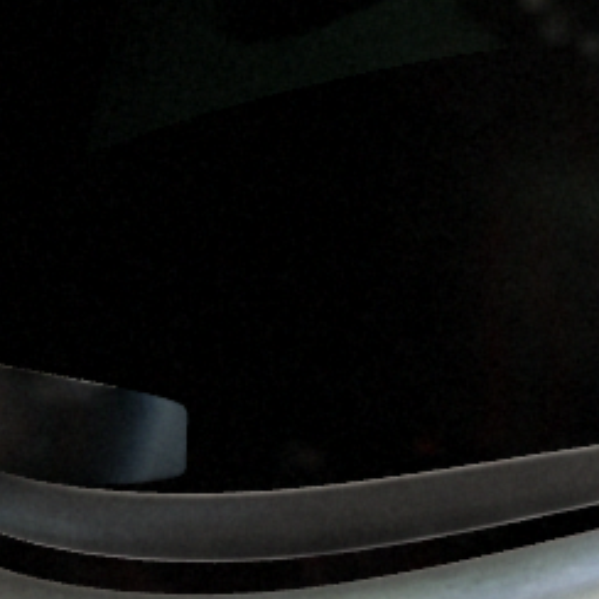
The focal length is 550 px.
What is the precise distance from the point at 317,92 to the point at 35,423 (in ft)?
2.673

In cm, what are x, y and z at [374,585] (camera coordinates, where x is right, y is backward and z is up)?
(0.9, -6.7, -3.9)

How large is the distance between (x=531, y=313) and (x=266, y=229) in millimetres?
405

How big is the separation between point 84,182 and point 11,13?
0.410 metres

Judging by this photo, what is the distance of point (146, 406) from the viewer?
0.131 meters

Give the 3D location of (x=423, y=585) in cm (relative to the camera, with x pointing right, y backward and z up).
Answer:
(1.6, -6.4, -3.8)

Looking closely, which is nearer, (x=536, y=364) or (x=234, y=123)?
(x=536, y=364)

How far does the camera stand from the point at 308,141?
818 millimetres

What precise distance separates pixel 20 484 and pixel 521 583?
8.3cm

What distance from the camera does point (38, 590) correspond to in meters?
0.069

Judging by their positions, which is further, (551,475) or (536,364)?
(536,364)

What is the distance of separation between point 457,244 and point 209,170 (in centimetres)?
44.4

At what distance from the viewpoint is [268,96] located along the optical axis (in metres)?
0.875

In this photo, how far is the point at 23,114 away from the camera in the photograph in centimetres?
83.1

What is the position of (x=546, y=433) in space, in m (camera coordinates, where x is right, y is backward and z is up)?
(0.279, -0.564, -0.150)

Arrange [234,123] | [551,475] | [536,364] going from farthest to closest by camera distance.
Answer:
[234,123]
[536,364]
[551,475]

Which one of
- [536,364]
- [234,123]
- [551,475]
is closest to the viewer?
[551,475]

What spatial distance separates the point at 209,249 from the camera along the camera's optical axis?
0.870 metres

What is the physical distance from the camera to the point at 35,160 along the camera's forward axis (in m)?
0.892

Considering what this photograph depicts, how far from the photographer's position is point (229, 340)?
81.8cm

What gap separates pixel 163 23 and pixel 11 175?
0.485m

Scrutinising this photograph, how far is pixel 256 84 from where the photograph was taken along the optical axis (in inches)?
35.23
